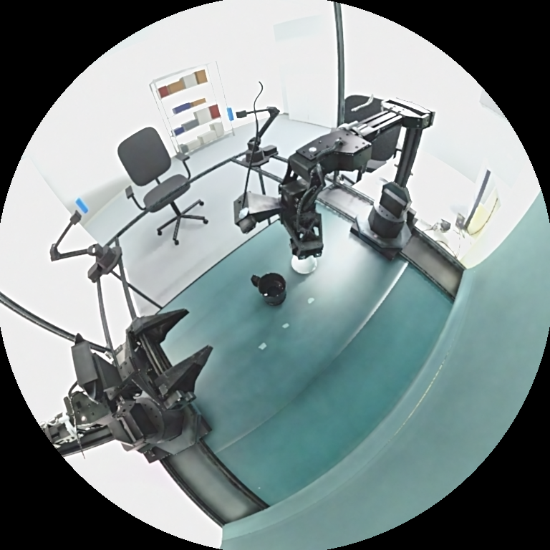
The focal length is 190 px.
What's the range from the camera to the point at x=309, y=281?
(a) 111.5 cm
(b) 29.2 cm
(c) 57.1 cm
c
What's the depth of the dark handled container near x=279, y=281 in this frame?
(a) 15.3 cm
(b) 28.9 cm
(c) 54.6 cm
c
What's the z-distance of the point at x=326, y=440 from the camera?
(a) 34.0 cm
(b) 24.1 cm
a
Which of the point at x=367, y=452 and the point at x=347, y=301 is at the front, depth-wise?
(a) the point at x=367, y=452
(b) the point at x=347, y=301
a
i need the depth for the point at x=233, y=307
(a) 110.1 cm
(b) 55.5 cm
b
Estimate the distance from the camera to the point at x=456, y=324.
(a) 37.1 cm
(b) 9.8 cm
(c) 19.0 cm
a
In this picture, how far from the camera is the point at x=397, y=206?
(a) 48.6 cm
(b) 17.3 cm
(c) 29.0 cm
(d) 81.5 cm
a
